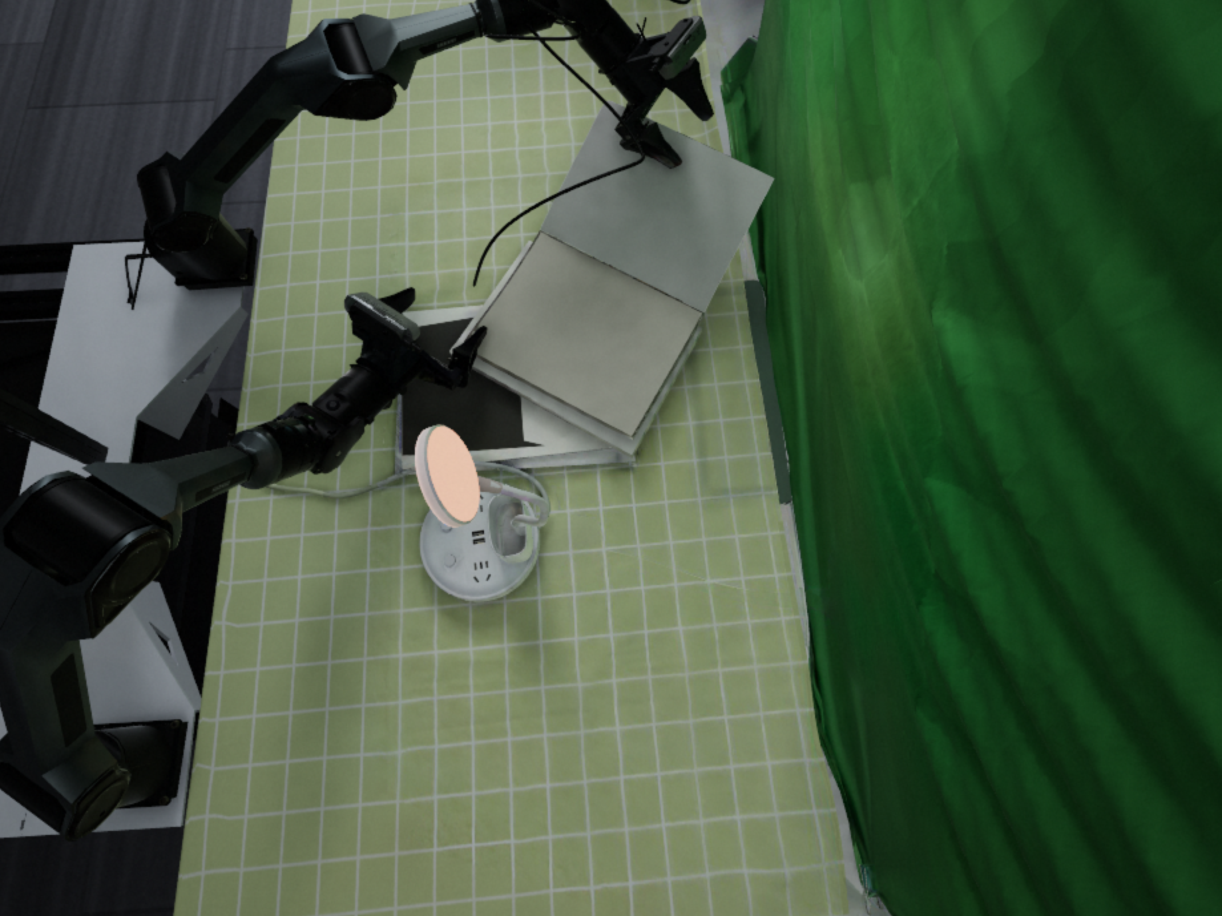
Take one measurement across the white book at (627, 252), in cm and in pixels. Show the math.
Real span: about 36.5 cm
Opposite edges: (546, 395), (692, 139)
Span in the image = sqrt((692 - 546)^2 + (395 - 139)^2) = 295 px
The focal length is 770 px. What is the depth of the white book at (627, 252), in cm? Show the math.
Distance = focal length * real span / span in the image = 770 * 36.5 / 295 = 95.3 cm
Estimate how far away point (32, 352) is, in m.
1.03
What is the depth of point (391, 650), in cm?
85.5
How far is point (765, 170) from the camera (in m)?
1.04
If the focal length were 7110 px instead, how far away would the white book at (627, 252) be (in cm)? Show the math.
Distance = focal length * real span / span in the image = 7110 * 36.5 / 295 = 879.7 cm
